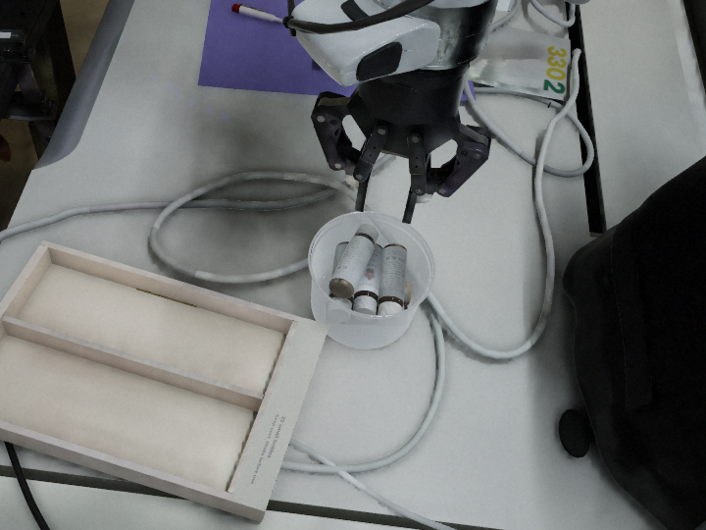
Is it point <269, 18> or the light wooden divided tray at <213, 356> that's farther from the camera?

point <269, 18>

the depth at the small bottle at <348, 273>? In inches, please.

28 inches

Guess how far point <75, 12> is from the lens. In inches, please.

81 inches

